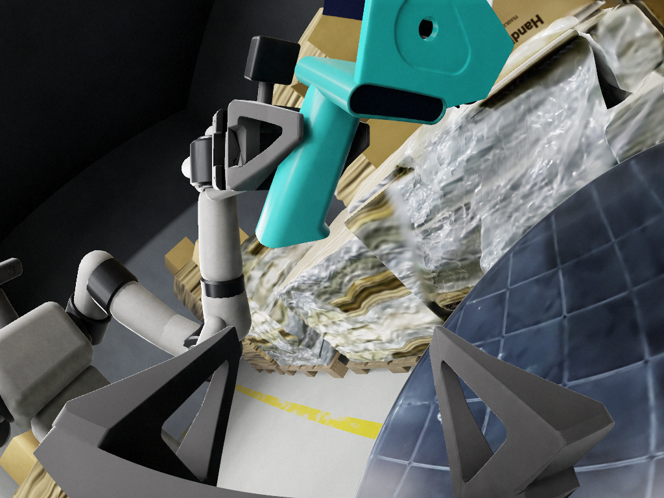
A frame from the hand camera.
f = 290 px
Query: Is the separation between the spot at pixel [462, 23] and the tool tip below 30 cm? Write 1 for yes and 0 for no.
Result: 1
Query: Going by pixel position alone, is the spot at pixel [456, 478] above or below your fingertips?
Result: below
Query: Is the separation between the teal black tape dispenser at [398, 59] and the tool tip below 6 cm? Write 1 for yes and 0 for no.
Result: 0
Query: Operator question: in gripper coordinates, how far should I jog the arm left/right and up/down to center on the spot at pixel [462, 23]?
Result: 6.5 cm right, 14.2 cm up
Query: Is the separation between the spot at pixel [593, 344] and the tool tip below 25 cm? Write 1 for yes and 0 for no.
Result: 0
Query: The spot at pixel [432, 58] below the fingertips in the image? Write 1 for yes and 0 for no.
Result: 0
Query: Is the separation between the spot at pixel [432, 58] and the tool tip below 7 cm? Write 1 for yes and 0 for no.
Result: 0
